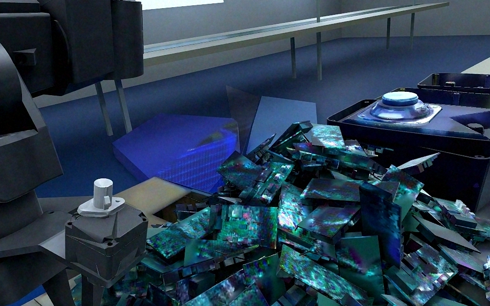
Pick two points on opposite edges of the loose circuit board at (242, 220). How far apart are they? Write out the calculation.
Actual span: about 3.4 cm
Edge pixels: (241, 244), (244, 205)
Apparent span = sqrt((244 - 241)^2 + (244 - 205)^2) = 39 px
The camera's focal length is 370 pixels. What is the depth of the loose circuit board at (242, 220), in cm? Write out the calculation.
Depth = focal length * actual span / apparent span = 370 * 3.4 / 39 = 32.3 cm
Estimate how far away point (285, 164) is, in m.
0.36
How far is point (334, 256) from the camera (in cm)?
31.2
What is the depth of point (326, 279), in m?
0.28
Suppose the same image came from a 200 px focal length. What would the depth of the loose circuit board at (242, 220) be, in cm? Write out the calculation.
Depth = focal length * actual span / apparent span = 200 * 3.4 / 39 = 17.4 cm
